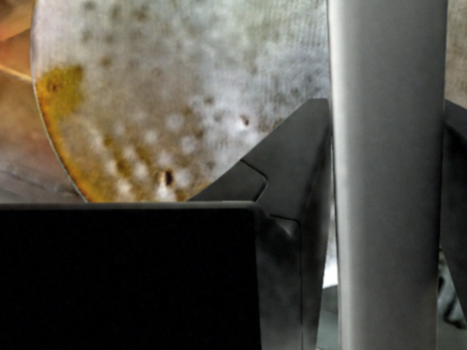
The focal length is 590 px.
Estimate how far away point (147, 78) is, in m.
0.33
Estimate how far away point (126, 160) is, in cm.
31.2
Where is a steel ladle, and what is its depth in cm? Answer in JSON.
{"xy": [372, 189], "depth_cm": 9.1}
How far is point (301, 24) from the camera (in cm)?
34.1
